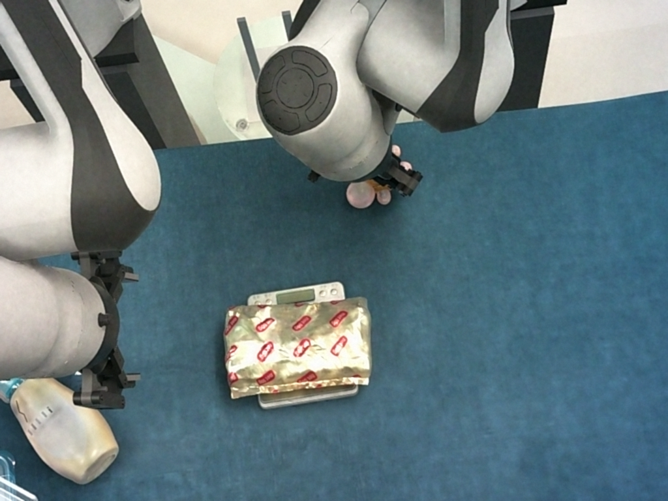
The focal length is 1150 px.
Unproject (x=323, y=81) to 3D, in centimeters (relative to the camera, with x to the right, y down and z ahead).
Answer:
(-0.9, -13.4, 91.2)

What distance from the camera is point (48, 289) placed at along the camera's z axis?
2.721 feet

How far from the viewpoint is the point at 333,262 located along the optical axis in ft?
4.084

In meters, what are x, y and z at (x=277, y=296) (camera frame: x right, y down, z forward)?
(-0.060, 0.049, 1.226)

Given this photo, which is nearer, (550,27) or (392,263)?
(392,263)

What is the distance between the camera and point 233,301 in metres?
1.240

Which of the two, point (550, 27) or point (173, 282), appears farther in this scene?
point (550, 27)

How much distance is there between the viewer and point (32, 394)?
1.173 m

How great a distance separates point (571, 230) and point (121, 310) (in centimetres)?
49.1

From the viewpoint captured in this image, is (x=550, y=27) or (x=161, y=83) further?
(x=161, y=83)

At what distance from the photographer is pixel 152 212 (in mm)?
820

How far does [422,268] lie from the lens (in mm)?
1234

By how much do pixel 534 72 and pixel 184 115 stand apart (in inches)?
21.67

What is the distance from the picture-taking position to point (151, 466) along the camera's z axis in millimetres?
1186

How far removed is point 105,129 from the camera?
2.569 ft

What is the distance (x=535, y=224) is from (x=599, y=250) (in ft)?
0.239

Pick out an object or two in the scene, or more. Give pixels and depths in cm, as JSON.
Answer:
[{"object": "cream bottle", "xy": [43, 411], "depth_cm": 116.7}]

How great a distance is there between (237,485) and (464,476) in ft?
0.753
